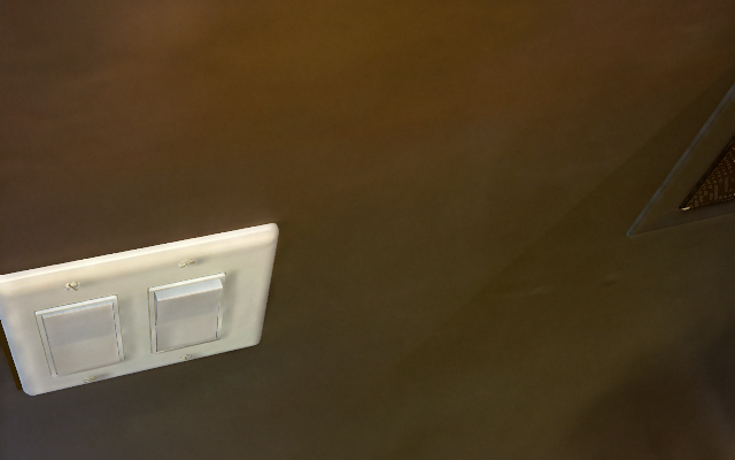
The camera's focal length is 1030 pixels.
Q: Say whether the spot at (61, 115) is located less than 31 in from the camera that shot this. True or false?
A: True.
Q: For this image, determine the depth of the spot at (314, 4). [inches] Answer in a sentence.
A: I'd estimate 12.6 in.
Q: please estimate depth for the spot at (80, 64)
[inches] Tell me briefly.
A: 12.2 in or so.
